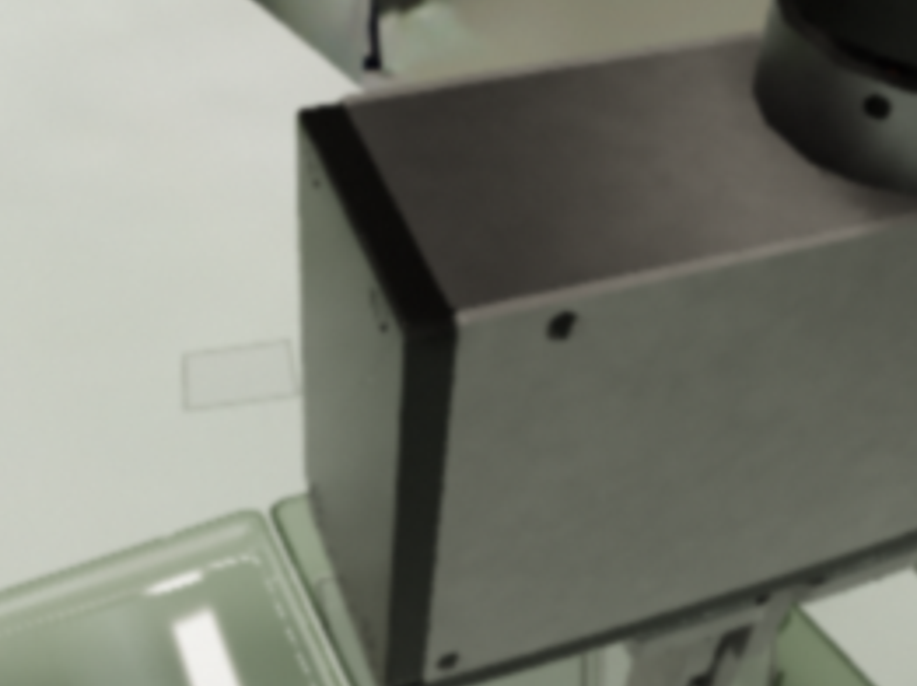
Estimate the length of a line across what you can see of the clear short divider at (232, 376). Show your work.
Physical span ~ 4.7 cm
Endpoints: (182, 383), (293, 368)
Apparent span = sqrt((293 - 182)**2 + (383 - 368)**2) = 112 px
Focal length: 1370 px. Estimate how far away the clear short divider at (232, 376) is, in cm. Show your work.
Depth = focal length * physical span / apparent span = 1370 * 4.7 / 112 = 57.5 cm
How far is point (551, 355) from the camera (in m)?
0.156
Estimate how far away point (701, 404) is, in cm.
17.3
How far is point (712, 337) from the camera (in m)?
0.163
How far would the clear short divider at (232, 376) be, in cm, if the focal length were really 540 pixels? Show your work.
Depth = focal length * physical span / apparent span = 540 * 4.7 / 112 = 22.7 cm
